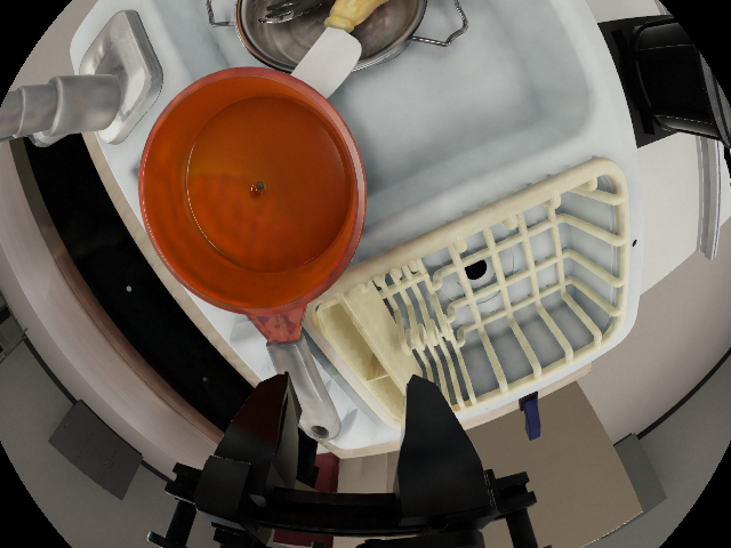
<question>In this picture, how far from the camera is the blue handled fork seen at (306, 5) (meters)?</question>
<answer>Around 0.097 meters.</answer>
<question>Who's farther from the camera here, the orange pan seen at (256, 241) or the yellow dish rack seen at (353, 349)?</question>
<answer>The yellow dish rack, by depth.</answer>
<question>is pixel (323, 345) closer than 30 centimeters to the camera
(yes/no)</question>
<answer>Yes</answer>
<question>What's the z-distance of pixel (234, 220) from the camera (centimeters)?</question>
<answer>Its depth is about 11.4 centimeters.</answer>
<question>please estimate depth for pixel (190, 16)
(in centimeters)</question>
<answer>Estimated at 9.1 centimeters.</answer>
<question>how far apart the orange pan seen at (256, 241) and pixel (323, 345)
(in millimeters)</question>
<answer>62 millimeters</answer>
